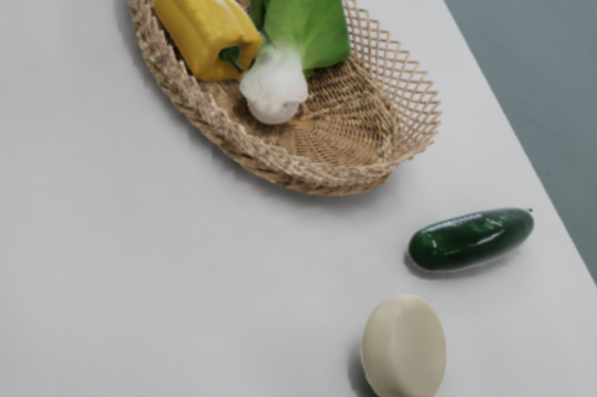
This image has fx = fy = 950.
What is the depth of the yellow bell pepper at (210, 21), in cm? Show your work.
Physical span ~ 6.3 cm
Opposite edges: (175, 43), (239, 4)
Apparent span = sqrt((239 - 175)**2 + (43 - 4)**2) = 75 px
Depth = focal length * physical span / apparent span = 950 * 6.3 / 75 = 79.8 cm
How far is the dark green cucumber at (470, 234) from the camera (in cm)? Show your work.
Physical span ~ 4.4 cm
Opposite edges: (465, 214), (478, 264)
Apparent span = sqrt((478 - 465)**2 + (264 - 214)**2) = 52 px
Depth = focal length * physical span / apparent span = 950 * 4.4 / 52 = 80.4 cm
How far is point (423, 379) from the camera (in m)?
0.66
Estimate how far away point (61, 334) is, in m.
0.57
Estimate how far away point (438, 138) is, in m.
0.94
